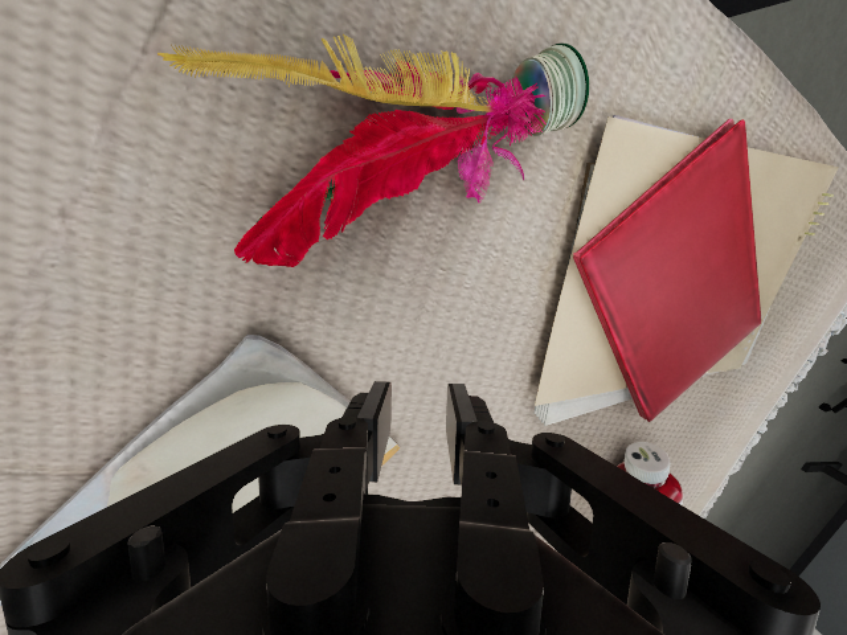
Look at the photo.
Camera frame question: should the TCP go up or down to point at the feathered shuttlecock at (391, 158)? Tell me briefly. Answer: Camera frame says up.
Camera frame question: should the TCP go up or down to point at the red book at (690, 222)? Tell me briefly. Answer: Camera frame says up.
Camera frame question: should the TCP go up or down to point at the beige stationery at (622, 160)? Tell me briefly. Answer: Camera frame says up.
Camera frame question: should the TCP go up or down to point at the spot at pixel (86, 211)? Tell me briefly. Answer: Camera frame says up.
